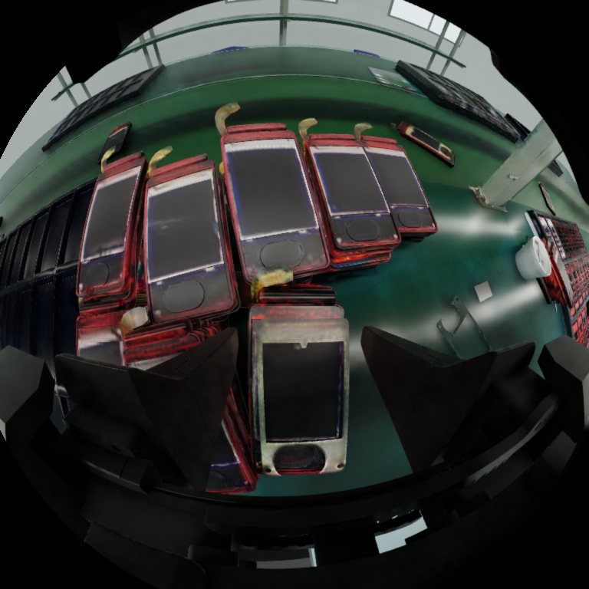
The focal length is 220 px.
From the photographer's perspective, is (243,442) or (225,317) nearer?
(243,442)

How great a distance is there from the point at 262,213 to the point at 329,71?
1.809 feet

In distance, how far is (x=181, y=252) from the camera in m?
0.12

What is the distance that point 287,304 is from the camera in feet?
0.39

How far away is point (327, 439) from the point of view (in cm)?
11.1

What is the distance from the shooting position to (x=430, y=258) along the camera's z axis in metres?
0.21

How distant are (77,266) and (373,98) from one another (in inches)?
21.98

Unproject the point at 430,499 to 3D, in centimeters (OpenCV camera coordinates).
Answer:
(2.3, 3.5, 2.1)

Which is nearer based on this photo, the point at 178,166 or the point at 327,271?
the point at 178,166

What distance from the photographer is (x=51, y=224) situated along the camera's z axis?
0.17 meters

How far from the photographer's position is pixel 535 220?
0.25 m

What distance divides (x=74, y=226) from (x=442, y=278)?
434 millimetres

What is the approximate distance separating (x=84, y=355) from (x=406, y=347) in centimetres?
18.5

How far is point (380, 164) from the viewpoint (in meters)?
0.17

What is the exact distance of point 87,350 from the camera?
3.92 inches

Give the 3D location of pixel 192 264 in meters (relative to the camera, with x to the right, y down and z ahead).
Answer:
(-0.057, -0.017, 0.116)

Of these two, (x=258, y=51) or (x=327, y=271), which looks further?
(x=258, y=51)
